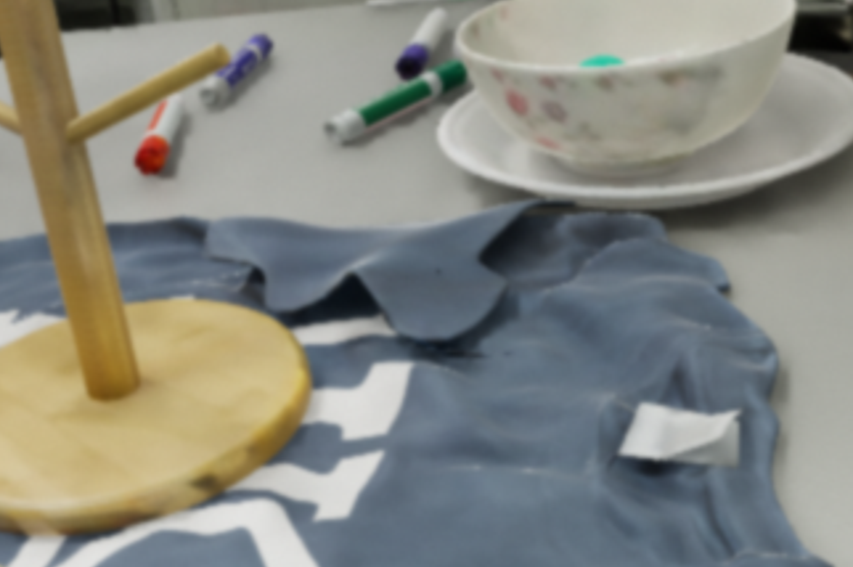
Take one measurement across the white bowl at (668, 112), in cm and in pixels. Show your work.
Real span ≈ 15.4 cm
Opposite edges: (476, 91), (783, 53)
Span in pixels = √((783 − 476)² + (91 − 53)²) = 309 px
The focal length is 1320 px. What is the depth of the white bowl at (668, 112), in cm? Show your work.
Distance from the camera = focal length × real span / span in pixels = 1320 × 15.4 / 309 = 65.8 cm
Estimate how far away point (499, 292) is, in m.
0.577
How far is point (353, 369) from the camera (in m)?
0.561
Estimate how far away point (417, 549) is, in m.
0.444
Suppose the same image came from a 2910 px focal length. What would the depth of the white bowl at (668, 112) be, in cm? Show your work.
Distance from the camera = focal length × real span / span in pixels = 2910 × 15.4 / 309 = 145.0 cm
